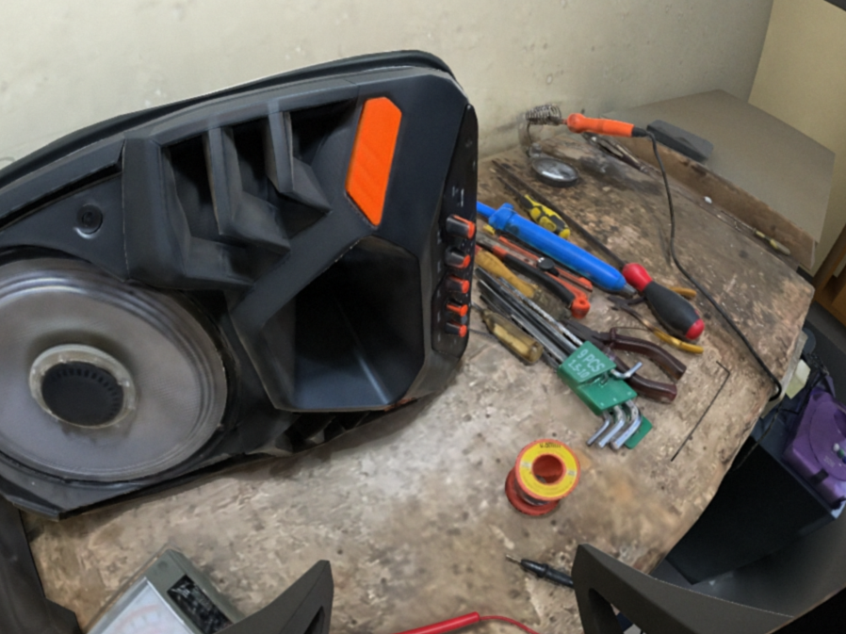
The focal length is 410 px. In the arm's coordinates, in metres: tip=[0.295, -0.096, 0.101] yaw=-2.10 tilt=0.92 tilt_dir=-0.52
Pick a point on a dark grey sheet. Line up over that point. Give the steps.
Dark grey sheet: at (14, 511)
Where the gripper would land: (438, 595)
Error right in the picture ≈ -0.407 m
Error up in the picture ≈ -0.016 m (measured in the arm's xy plane; from this camera angle, the point appears above the landing spot)
Picture right, in the arm's axes = (cos(yaw), sin(yaw)) = (cos(-2.10), sin(-2.10)) = (-0.505, -0.863)
Picture up, in the arm's axes = (-sin(yaw), cos(yaw)) = (0.863, -0.505)
Move = error right × picture right + error up × picture up = -0.407 × (-0.505, -0.863) + (-0.016) × (0.863, -0.505) = (0.192, 0.359) m
Goal = tip + move = (0.295, -0.096) + (0.192, 0.359) = (0.487, 0.263) m
Distance to move = √(0.192² + 0.359²) = 0.407 m
Lined up to begin with (within 0.02 m)? 0.407 ≥ 0.02, so no
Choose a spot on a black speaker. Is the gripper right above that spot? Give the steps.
Black speaker: at (161, 225)
Where the gripper would land: (438, 595)
Error right in the picture ≈ -0.113 m
Error up in the picture ≈ 0.104 m
Picture right, in the arm's axes = (cos(yaw), sin(yaw)) = (cos(-2.10), sin(-2.10)) = (-0.505, -0.863)
Picture up, in the arm's axes = (-sin(yaw), cos(yaw)) = (0.863, -0.505)
Move = error right × picture right + error up × picture up = -0.113 × (-0.505, -0.863) + 0.104 × (0.863, -0.505) = (0.147, 0.045) m
Goal = tip + move = (0.295, -0.096) + (0.147, 0.045) = (0.442, -0.051) m
Distance to move = √(0.147² + 0.045²) = 0.154 m
Lined up (within 0.02 m)? 0.154 ≥ 0.02, so no
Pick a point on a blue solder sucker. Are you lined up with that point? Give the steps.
Blue solder sucker: at (530, 232)
Where the gripper would land: (438, 595)
Error right in the picture ≈ 0.116 m
Error up in the picture ≈ 0.363 m
Picture right, in the arm's axes = (cos(yaw), sin(yaw)) = (cos(-2.10), sin(-2.10)) = (-0.505, -0.863)
Picture up, in the arm's axes = (-sin(yaw), cos(yaw)) = (0.863, -0.505)
Move = error right × picture right + error up × picture up = 0.116 × (-0.505, -0.863) + 0.363 × (0.863, -0.505) = (0.255, -0.283) m
Goal = tip + move = (0.295, -0.096) + (0.255, -0.283) = (0.550, -0.379) m
Distance to move = √(0.255² + (-0.283)²) = 0.381 m
Lined up (within 0.02 m)? 0.381 ≥ 0.02, so no
